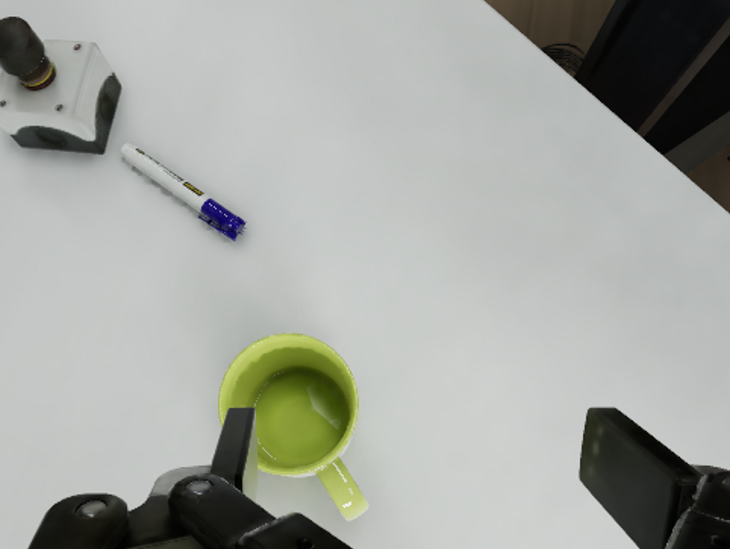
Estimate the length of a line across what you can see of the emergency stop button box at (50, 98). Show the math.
True span ≈ 9.0 cm
Edges: (46, 149), (55, 39)
Span in pixels = √((55 - 46)² + (149 - 39)²) = 110 px
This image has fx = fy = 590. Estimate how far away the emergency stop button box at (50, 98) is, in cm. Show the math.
Distance = focal length · true span / span in pixels = 590 · 9.0 / 110 = 48.3 cm
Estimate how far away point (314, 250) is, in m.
0.481
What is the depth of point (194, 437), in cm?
44.7
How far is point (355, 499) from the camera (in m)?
0.353
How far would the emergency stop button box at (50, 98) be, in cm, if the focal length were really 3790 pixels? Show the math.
Distance = focal length · true span / span in pixels = 3790 · 9.0 / 110 = 310.1 cm
